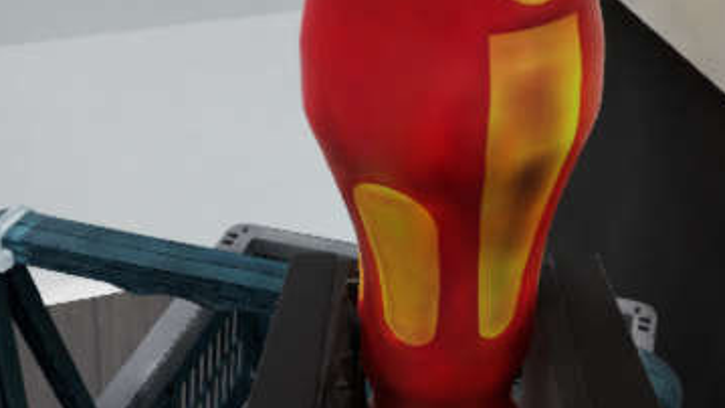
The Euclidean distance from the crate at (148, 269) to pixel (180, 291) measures 1.0 cm.
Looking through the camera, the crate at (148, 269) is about 24.4 cm away.
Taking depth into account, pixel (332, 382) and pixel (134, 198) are 189.4 cm apart.
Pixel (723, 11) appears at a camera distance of 31.4 cm.
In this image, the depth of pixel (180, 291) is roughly 24.4 cm.
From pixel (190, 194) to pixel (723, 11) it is 170.2 cm.
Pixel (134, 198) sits 193.8 cm from the camera.
